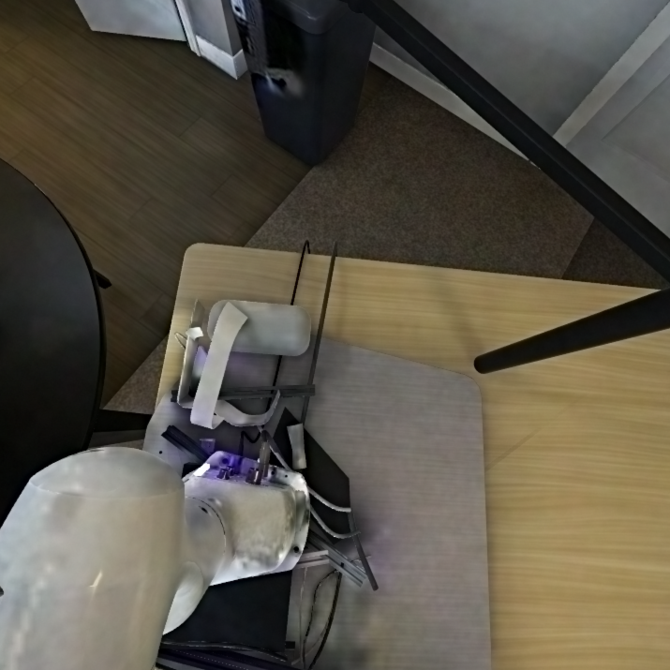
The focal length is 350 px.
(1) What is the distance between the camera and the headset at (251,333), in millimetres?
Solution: 561mm
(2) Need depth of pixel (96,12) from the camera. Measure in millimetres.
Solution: 1594mm
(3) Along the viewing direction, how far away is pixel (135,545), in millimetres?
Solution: 212mm
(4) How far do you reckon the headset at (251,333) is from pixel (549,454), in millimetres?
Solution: 602mm
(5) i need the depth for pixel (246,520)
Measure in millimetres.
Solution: 460mm
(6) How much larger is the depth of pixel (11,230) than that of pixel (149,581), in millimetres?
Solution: 443mm
